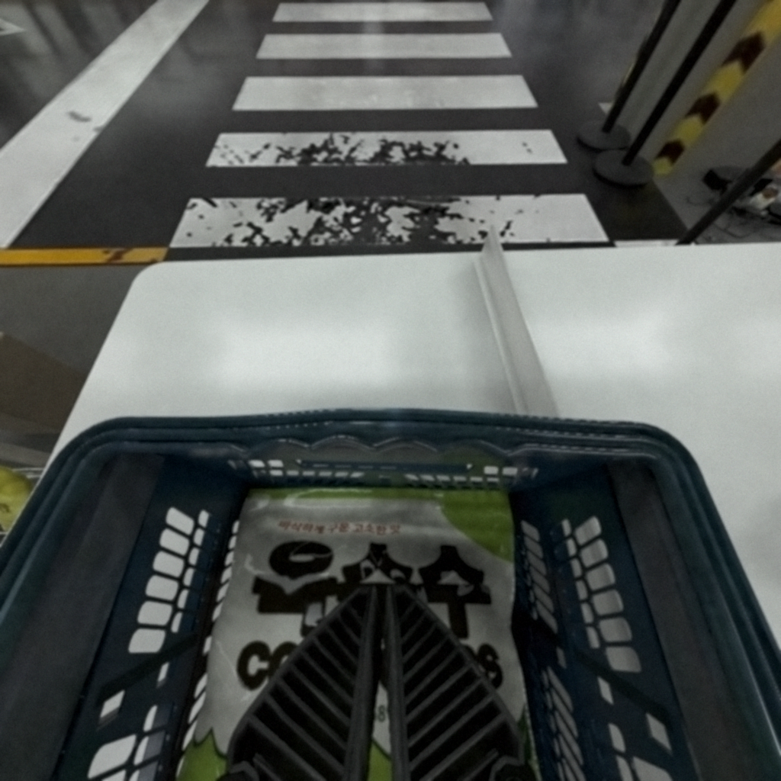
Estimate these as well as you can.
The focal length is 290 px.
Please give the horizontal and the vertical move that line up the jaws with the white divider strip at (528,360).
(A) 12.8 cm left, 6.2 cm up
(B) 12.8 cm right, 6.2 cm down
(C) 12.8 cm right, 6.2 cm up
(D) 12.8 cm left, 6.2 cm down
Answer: (C)
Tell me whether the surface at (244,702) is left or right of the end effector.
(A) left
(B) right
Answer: (A)
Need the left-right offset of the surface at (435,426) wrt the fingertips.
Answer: 1.7 cm right
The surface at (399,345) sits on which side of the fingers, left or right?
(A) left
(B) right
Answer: (B)
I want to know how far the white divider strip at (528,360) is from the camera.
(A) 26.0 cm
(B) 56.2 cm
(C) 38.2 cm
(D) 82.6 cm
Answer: (A)
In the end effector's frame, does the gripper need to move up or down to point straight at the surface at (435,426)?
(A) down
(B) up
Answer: (B)
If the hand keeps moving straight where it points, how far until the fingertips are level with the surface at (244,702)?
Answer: 0.6 cm
